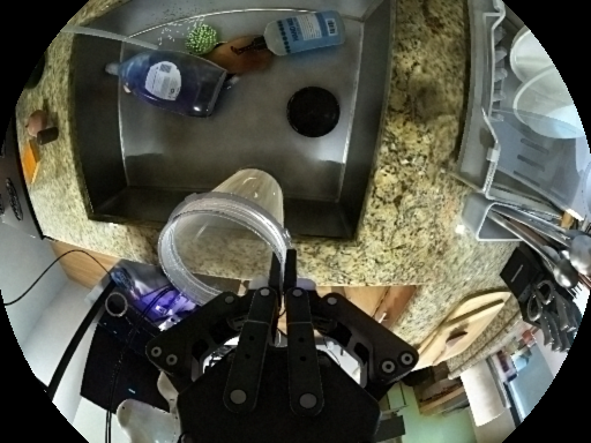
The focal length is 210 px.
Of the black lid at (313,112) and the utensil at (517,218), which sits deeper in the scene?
black lid
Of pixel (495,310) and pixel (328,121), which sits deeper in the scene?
pixel (495,310)
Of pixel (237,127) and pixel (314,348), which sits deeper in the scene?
pixel (237,127)
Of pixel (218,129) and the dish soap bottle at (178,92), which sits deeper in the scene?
pixel (218,129)
